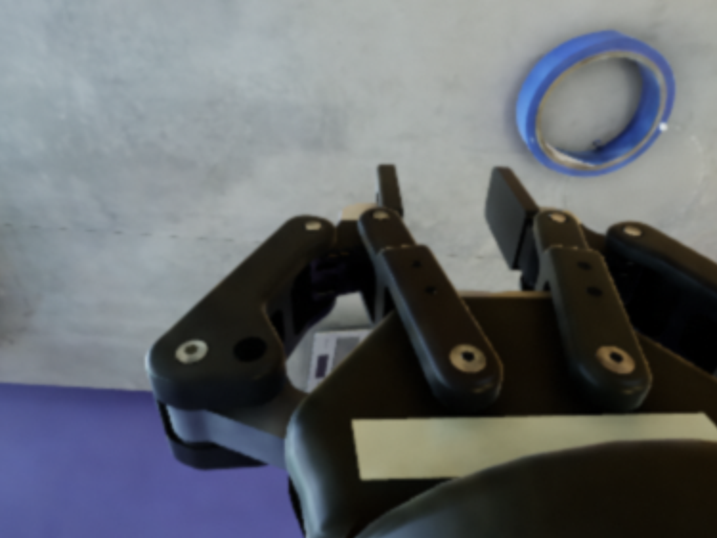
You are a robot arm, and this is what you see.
Tell me how far into the scene the blue masking tape at x=599, y=48 sits, measured from the camera. Measure in centimetres.
approximately 25.5 cm
What distance separates the point at x=513, y=4 from the camera in centimetres?
approximately 26.3 cm
How far from the camera would you say the point at x=454, y=205 is in centimetres?
approximately 36.0 cm
distance from camera to the point at x=331, y=100 in centimetres?
approximately 31.0 cm
